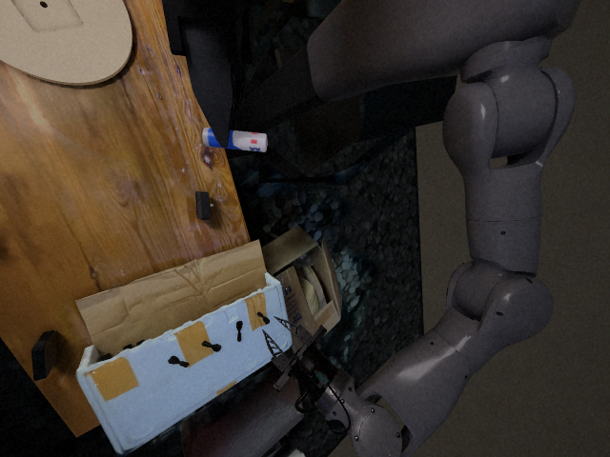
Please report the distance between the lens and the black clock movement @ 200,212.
461 millimetres
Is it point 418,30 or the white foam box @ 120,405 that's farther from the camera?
the white foam box @ 120,405
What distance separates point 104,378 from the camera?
386 millimetres
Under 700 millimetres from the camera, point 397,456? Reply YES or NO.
YES
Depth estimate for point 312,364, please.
385 millimetres
